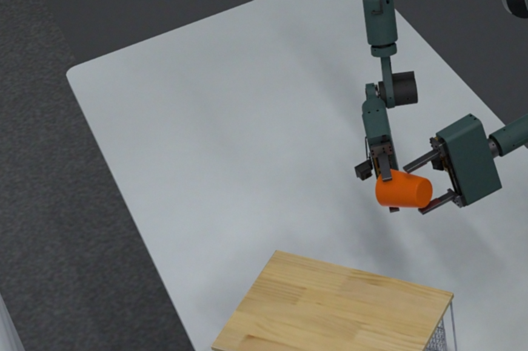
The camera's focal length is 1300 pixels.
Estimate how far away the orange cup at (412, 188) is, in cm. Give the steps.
True span ≈ 10.3 cm
Edges: (375, 187), (432, 190)
Apparent span = sqrt((432 - 375)^2 + (190 - 187)^2) = 57 px
Distance from the camera = focal length * true span / apparent span = 1300 * 10.3 / 57 = 234.9 cm
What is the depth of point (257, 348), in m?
2.318
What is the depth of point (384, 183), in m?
2.351
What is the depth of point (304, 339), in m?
2.312
